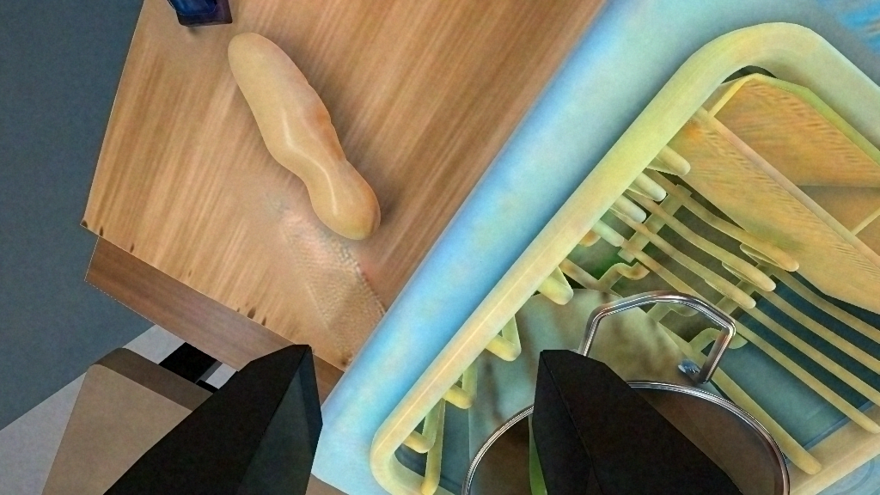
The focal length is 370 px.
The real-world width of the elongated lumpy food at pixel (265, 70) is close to 3.0 centimeters.
